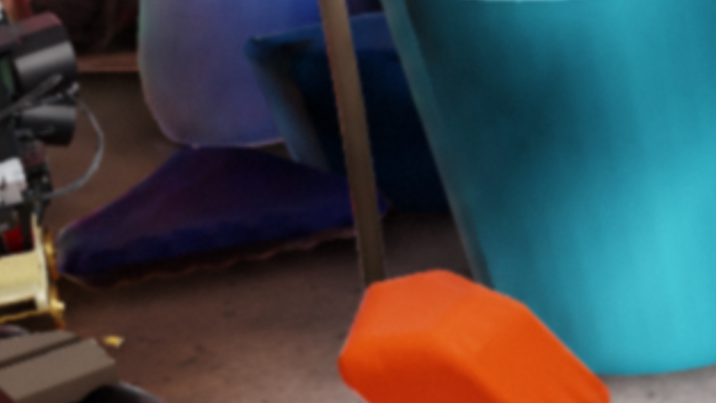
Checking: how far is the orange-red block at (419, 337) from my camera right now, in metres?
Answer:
3.49
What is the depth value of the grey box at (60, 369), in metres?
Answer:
3.45
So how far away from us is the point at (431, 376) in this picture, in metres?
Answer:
3.49
